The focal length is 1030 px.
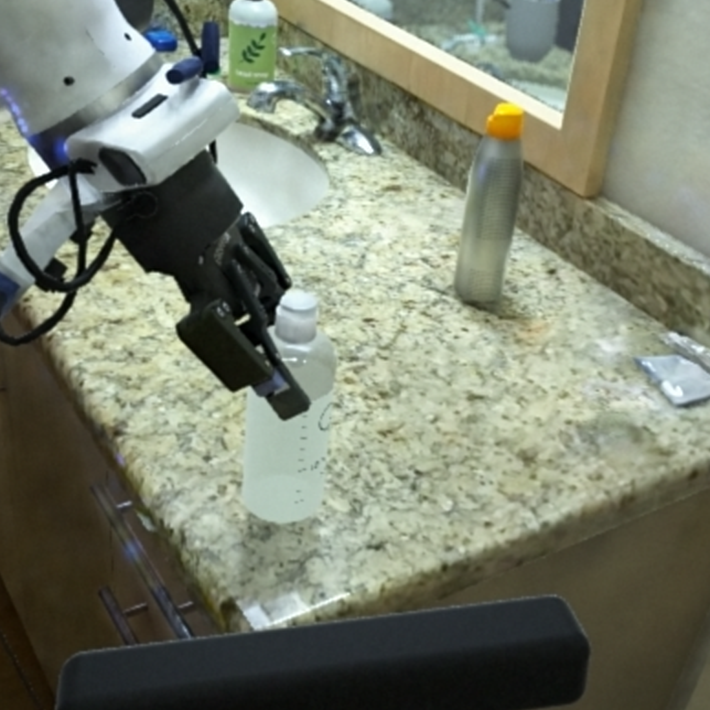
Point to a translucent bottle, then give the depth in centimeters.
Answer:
(293, 456), 67.4 centimeters

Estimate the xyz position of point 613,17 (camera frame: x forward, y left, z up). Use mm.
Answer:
(985, -252, 329)

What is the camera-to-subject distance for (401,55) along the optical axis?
1.311 meters

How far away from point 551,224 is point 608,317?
156mm

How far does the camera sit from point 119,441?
80.1 centimetres

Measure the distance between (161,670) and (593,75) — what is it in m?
0.851

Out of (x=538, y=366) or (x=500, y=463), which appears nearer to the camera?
(x=500, y=463)

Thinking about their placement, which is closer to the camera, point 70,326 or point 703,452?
point 703,452

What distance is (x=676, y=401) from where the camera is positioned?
0.900m

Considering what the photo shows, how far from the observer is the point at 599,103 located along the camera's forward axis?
1.028m

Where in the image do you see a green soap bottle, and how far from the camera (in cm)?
(260, 64), 146.7 cm

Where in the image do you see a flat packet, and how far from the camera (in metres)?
[674, 368], 0.945 metres

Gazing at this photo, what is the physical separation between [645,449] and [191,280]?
17.01 inches

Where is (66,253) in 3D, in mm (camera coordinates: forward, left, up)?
(1045, 286, 101)

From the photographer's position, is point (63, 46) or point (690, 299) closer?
point (63, 46)

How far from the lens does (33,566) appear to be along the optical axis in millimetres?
1398

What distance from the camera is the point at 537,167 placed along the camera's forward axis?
1132 millimetres

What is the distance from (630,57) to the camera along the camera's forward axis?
1.008 meters

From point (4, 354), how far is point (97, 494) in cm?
44.2

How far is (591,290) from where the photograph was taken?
1074mm
